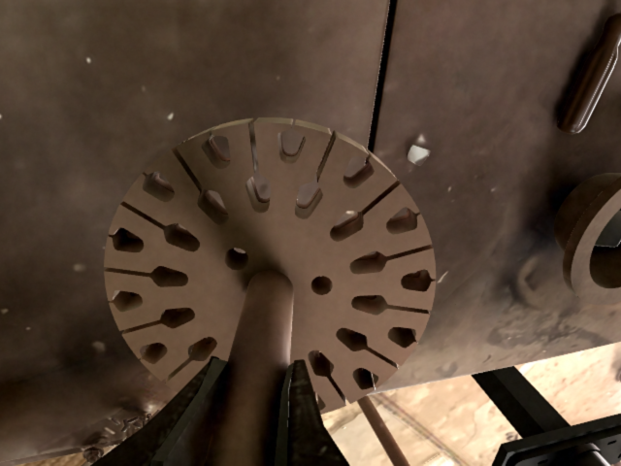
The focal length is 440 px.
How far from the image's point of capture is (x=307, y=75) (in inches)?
9.50

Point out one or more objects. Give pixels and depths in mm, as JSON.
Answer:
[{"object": "slotted disc", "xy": [271, 301], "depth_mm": 144}]

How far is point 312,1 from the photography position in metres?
0.224

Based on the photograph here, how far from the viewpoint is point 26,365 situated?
0.897 ft

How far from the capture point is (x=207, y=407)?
97 millimetres

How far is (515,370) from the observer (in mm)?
658

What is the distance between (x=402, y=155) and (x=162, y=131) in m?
0.147

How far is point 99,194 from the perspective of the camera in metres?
0.238

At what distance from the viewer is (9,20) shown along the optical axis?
191 millimetres

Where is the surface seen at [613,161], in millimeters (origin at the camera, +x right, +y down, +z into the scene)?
(236, -56, 345)

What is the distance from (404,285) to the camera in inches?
6.74

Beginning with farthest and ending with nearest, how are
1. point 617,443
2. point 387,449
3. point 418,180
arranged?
point 387,449
point 617,443
point 418,180

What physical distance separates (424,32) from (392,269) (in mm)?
156

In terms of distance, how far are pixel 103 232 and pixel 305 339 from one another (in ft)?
0.465

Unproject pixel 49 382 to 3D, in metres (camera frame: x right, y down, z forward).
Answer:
(-0.169, 0.096, 0.284)

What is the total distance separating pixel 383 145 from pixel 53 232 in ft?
0.647

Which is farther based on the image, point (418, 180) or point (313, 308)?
point (418, 180)

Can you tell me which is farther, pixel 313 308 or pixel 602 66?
pixel 602 66
